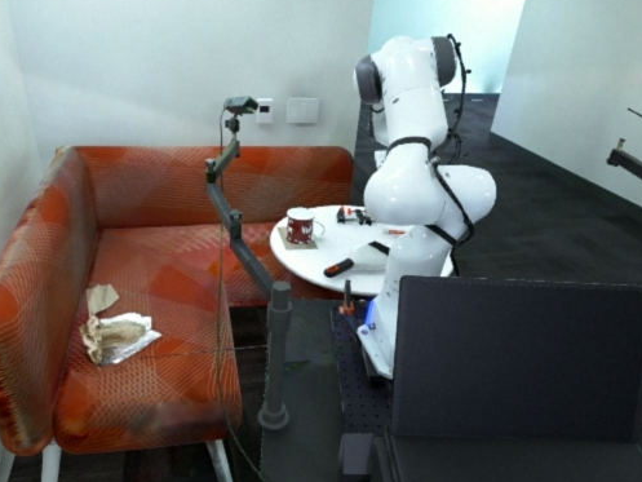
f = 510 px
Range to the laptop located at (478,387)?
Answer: 0.73 meters
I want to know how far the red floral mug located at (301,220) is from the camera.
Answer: 1.62 meters
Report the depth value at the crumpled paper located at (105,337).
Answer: 1.56 meters
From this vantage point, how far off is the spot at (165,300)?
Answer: 1.78 meters
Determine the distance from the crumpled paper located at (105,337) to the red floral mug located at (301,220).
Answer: 0.73 meters
